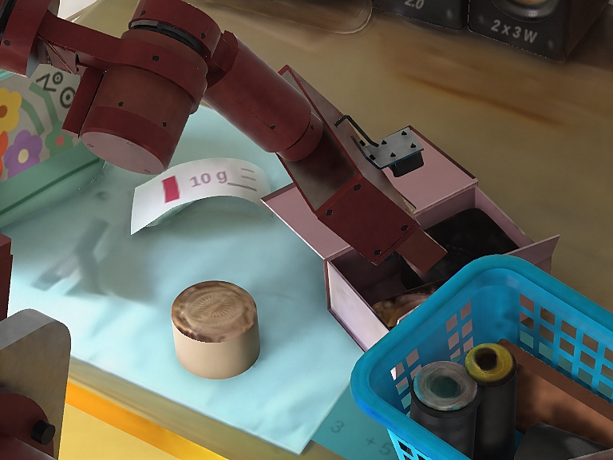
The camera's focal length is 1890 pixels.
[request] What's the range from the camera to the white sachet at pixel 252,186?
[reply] Approx. 1.57 m
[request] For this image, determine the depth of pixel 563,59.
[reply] Approx. 1.69 m
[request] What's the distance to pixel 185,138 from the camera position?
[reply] Approx. 1.65 m
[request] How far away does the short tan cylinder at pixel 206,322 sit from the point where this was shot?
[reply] Approx. 1.44 m
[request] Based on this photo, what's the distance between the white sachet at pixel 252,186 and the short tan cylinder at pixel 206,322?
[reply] Approx. 0.17 m
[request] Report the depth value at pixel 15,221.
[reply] Approx. 1.60 m
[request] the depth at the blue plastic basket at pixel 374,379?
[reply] Approx. 1.31 m
